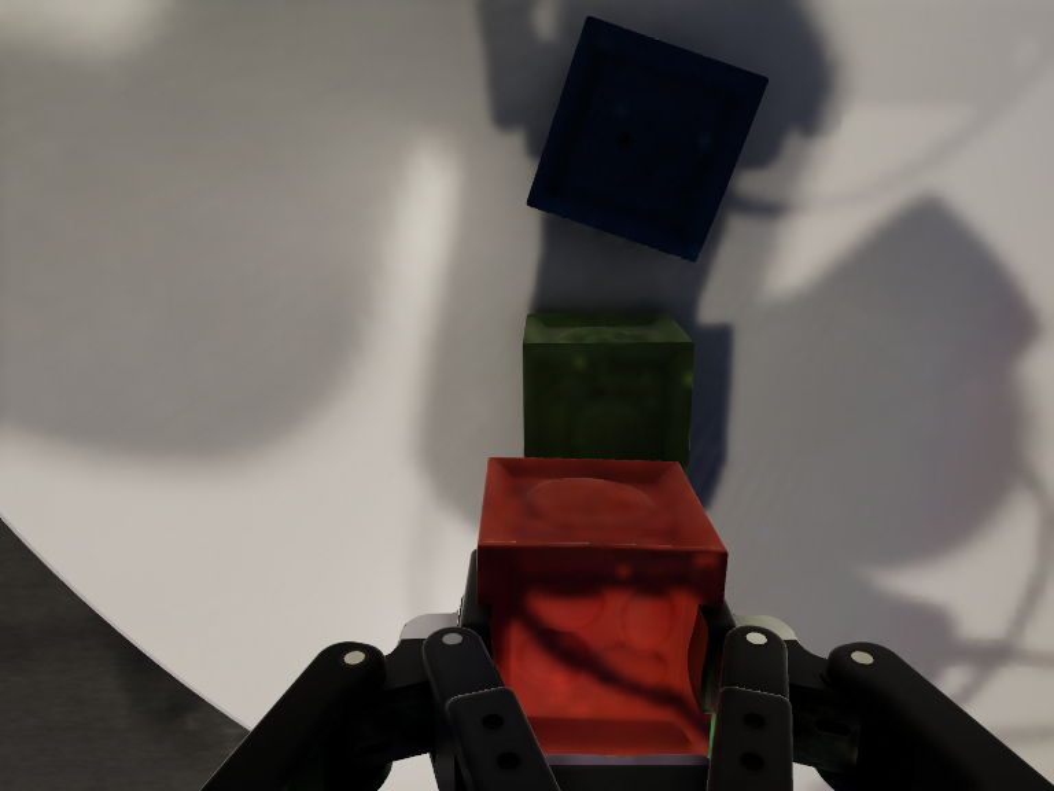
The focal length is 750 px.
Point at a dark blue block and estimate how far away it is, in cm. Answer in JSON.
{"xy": [619, 148], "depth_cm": 22.0}
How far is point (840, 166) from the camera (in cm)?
26.8
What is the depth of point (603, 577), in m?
0.167
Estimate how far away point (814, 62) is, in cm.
25.9
